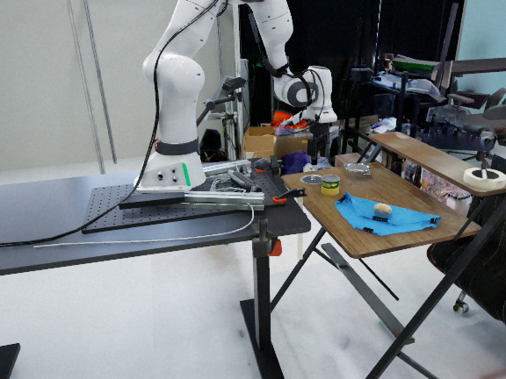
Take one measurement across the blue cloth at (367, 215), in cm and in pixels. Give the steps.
Physical size ≈ 28.7 cm
Edge pixels: (335, 207), (422, 229)
Apparent size = √((422 - 335)² + (229 - 207)²) = 90 px
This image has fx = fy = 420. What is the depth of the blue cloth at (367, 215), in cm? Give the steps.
Depth = focal length · physical size / apparent size = 420 · 28.7 / 90 = 133.9 cm
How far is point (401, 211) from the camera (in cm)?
137.3
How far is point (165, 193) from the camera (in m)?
1.26
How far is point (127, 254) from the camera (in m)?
1.09
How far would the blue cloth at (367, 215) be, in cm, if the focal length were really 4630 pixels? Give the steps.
Depth = focal length · physical size / apparent size = 4630 · 28.7 / 90 = 1476.5 cm
